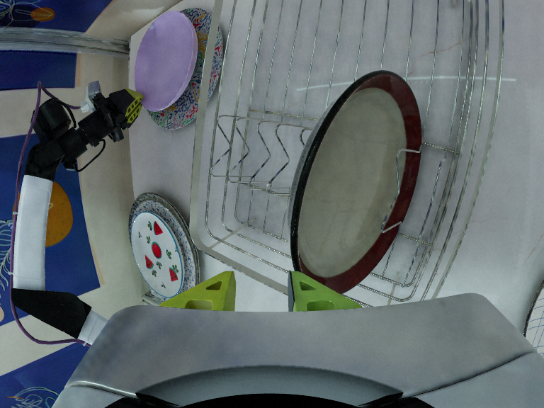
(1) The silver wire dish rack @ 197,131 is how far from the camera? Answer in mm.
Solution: 321
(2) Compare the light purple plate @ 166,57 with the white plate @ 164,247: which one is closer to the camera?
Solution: light purple plate
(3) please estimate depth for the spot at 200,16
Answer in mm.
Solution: 419
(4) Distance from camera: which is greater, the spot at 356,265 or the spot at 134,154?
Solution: spot at 134,154
